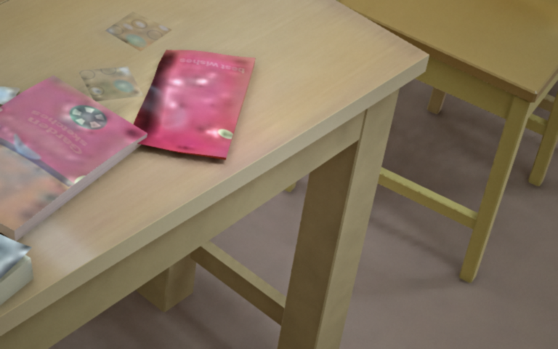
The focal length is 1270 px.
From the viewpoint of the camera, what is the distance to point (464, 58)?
7.184ft

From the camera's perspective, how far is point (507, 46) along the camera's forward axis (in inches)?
87.98

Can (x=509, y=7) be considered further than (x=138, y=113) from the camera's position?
Yes

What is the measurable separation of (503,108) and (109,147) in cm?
94.5

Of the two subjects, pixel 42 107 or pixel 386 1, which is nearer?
pixel 42 107

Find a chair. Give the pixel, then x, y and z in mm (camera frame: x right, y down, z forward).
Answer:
[439, 99], at (359, -166, 2824)

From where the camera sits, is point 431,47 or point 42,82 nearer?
point 42,82

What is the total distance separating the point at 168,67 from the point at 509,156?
840 millimetres

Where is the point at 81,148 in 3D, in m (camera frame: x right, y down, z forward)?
(-0.228, -0.030, 1.458)

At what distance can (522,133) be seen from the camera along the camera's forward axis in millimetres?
2225

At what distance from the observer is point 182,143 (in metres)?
1.503

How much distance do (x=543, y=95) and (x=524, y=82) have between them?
11.9 cm

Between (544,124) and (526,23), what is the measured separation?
1.229 feet

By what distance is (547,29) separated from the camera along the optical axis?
90.21 inches

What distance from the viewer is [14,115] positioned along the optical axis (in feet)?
4.882

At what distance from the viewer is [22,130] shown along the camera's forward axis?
57.85 inches

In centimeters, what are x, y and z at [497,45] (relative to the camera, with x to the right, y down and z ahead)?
(38.5, -22.7, 223.2)

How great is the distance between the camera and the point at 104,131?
1.486 m

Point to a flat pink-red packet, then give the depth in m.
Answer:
(176, 105), 1.556 m
